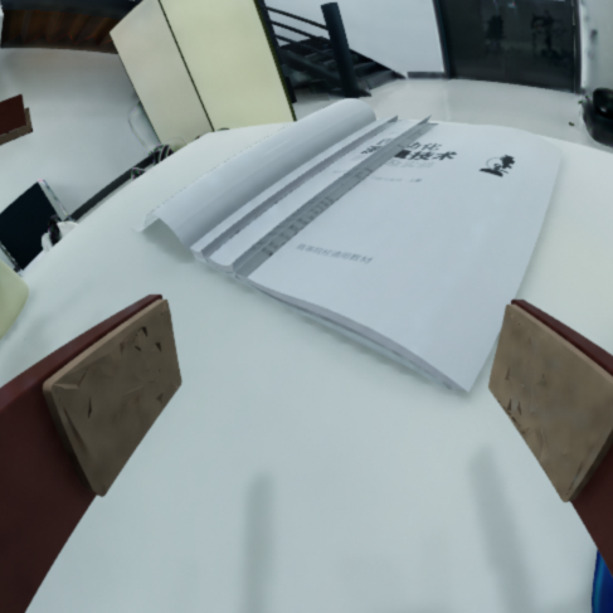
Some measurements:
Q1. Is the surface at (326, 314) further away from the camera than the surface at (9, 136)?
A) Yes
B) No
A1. B) No

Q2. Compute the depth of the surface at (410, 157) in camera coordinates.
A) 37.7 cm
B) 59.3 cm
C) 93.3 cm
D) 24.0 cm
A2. D) 24.0 cm

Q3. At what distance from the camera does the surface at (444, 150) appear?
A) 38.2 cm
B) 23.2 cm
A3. B) 23.2 cm

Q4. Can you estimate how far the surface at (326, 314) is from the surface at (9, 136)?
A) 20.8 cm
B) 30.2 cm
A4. B) 30.2 cm

